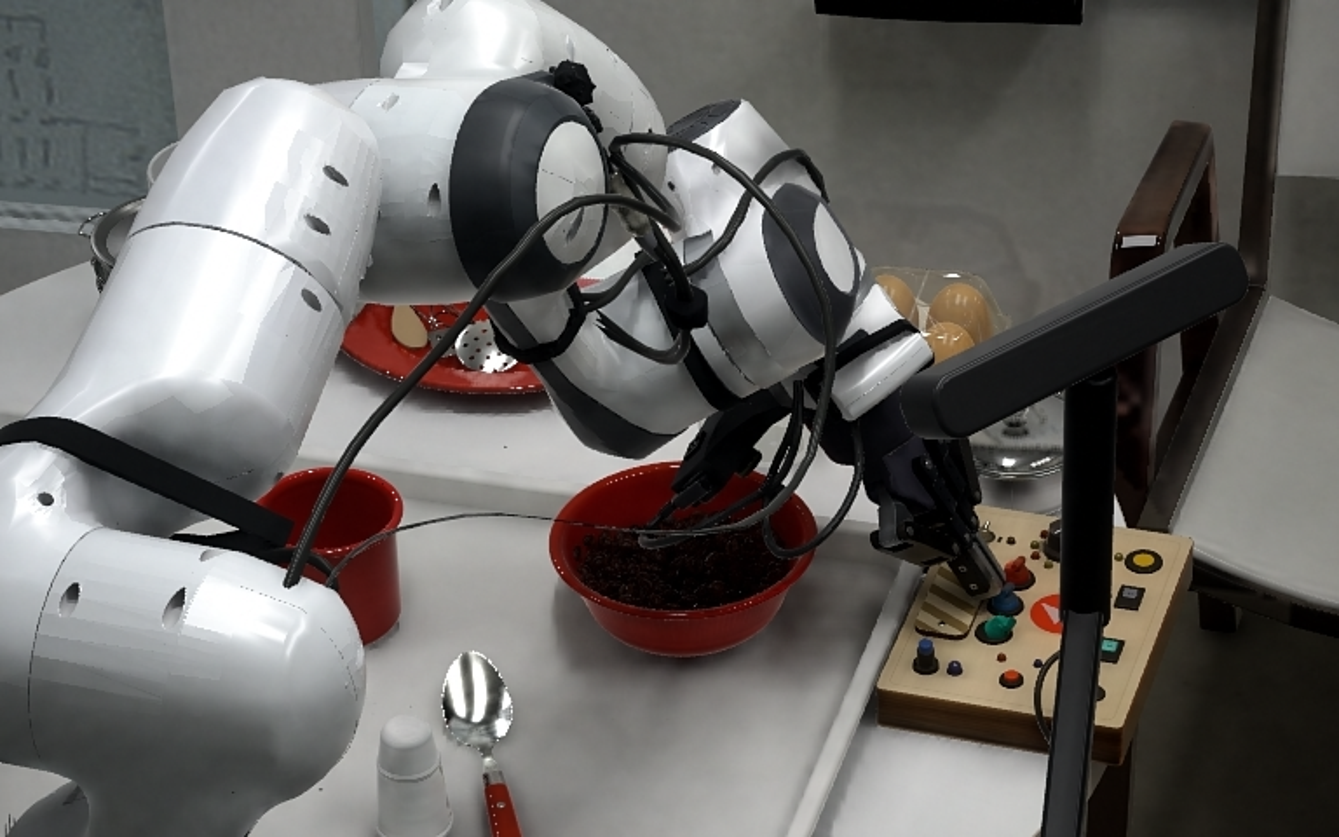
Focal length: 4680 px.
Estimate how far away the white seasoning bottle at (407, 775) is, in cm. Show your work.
Real size ≈ 3.8 cm
Opposite edges: (376, 775), (442, 775)
Apparent size = 442 − 376 = 66 px
Depth = focal length × real size / apparent size = 4680 × 3.8 / 66 = 269.5 cm
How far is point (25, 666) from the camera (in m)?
2.005
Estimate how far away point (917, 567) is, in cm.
284.4
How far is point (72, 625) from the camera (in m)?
2.001
